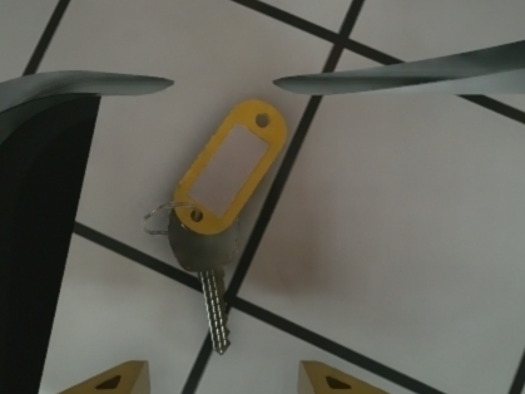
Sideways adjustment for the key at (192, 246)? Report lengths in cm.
Left 1.0 cm
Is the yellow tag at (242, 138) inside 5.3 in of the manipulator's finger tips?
Yes
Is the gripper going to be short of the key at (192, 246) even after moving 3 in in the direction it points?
No
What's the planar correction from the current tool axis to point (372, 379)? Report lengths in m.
Right 0.051 m and down 0.021 m
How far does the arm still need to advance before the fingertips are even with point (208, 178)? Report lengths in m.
0.035 m
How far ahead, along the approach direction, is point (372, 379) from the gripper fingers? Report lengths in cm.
1.5 cm
